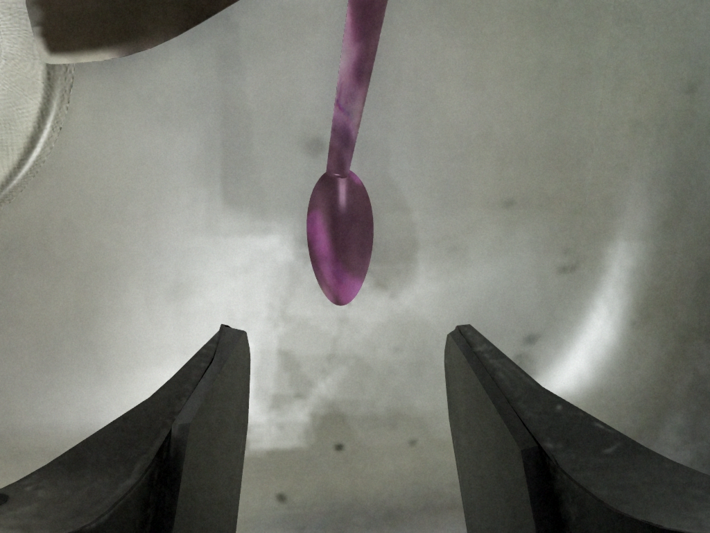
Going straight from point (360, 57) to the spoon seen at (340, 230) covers 1.8 in.
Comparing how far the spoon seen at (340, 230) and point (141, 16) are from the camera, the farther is the spoon seen at (340, 230).
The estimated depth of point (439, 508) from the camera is 9.0 in.
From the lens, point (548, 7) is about 7.3 in away.
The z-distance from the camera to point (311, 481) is 9.1 in.
